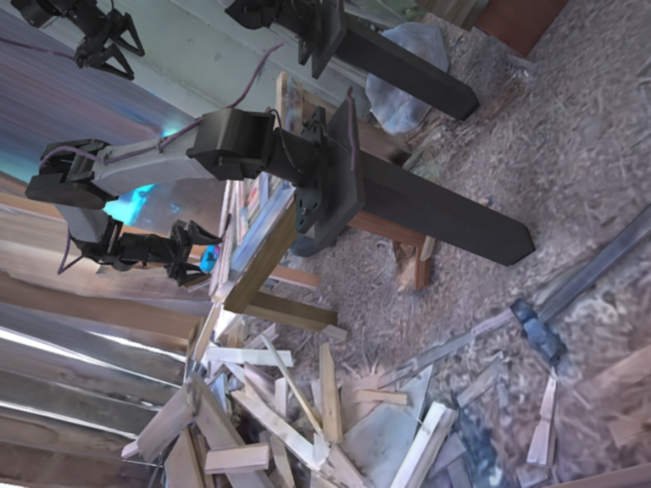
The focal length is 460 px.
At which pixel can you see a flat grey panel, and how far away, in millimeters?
[378,433], 891 millimeters

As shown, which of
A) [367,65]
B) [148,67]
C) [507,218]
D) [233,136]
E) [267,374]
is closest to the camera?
[233,136]

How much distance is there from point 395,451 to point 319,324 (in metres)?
0.380

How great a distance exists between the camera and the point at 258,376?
113.9cm

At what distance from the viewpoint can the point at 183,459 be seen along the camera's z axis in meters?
1.122

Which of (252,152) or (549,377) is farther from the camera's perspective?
(549,377)

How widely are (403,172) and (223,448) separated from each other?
74.0 cm

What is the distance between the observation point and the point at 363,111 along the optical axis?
1.389 m

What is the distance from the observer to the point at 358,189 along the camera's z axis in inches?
21.80

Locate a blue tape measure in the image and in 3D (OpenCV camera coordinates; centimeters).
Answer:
(205, 257), at (-27.2, 3.2, 104.3)

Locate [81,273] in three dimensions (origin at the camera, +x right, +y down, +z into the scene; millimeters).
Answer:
(-882, 106, 1662)

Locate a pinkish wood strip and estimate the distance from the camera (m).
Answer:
(228, 249), 1.023 m

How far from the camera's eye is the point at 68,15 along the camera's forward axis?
87.9 centimetres

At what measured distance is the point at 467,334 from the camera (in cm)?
83.5

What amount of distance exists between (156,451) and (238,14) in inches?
43.19

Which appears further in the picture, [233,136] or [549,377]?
[549,377]

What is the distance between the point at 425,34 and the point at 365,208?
0.772 m

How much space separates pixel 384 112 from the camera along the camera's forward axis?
51.02 inches

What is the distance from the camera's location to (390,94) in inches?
50.94

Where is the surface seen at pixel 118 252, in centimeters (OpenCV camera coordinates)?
(-43.3, 1.7, 95.9)

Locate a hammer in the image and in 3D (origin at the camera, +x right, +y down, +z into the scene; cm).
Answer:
(565, 299), at (35.2, 8.1, 67.2)
